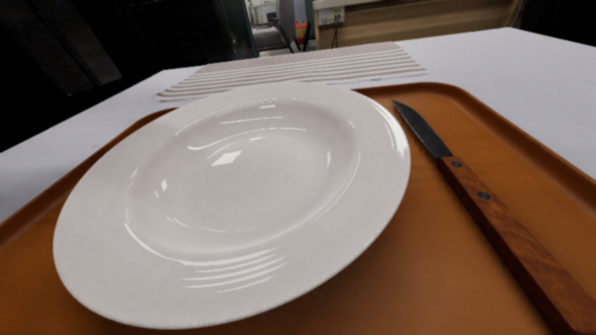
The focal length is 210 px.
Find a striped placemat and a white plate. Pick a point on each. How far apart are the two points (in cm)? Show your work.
Striped placemat: at (311, 67), depth ~ 39.0 cm
White plate: at (227, 181), depth ~ 15.4 cm
Offset in the image plane ~ 21.5 cm
Depth offset = 39.0 - 15.4 = 23.6 cm
Total distance = sqrt(offset in the image plane**2 + depth offset**2) = sqrt(21.5**2 + 23.6**2) = 31.9 cm
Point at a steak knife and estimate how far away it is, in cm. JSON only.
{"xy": [529, 266], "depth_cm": 8.5}
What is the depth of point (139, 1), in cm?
116.0
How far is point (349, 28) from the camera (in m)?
1.417
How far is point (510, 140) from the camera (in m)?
0.155
